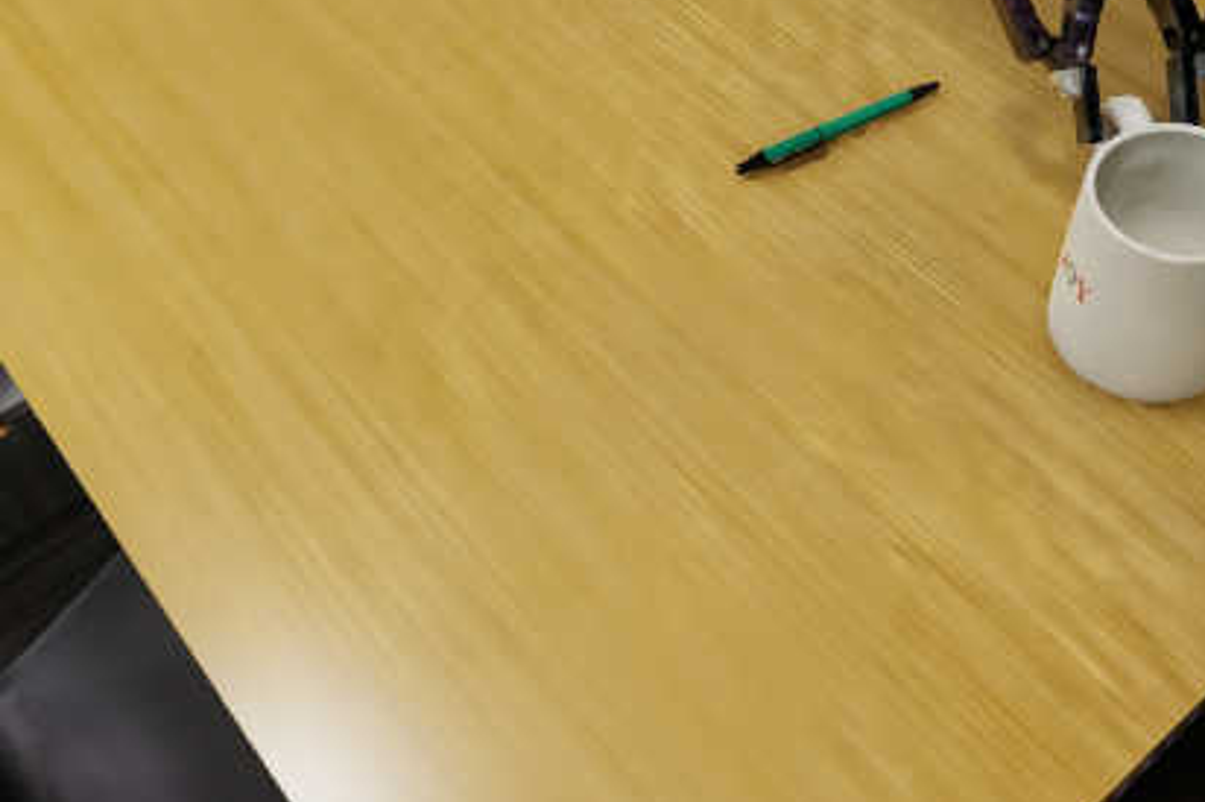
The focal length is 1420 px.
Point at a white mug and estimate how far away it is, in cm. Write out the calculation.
Location: (1153, 200)
Edges: (1126, 397), (1200, 126)
Size in pixels = sqrt((1200 - 1126)**2 + (397 - 126)**2) = 281 px
Physical size ~ 13.6 cm
Depth = focal length * physical size / size in pixels = 1420 * 13.6 / 281 = 68.7 cm
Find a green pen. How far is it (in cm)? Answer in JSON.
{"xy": [794, 144], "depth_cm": 81.4}
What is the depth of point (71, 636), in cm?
99.9
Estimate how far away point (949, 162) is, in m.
0.815
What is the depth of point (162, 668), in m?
1.008
